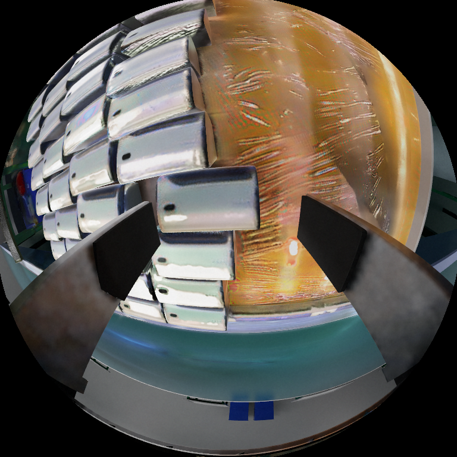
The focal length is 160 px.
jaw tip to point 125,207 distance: 8.1 centimetres.
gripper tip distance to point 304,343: 30.5 centimetres.
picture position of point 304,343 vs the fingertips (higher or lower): Lower.
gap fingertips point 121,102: 11.3 centimetres.
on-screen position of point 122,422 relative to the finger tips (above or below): Below.
